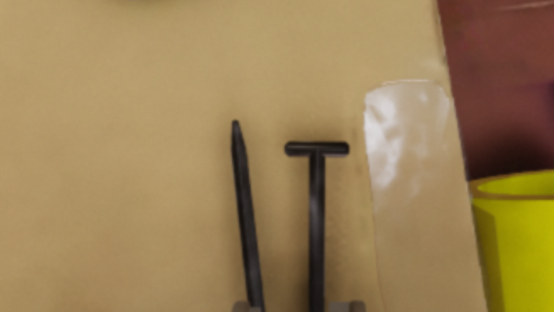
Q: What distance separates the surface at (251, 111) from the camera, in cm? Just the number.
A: 16.2
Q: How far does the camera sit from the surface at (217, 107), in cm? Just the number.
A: 16.4
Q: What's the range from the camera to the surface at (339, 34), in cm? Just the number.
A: 15.7
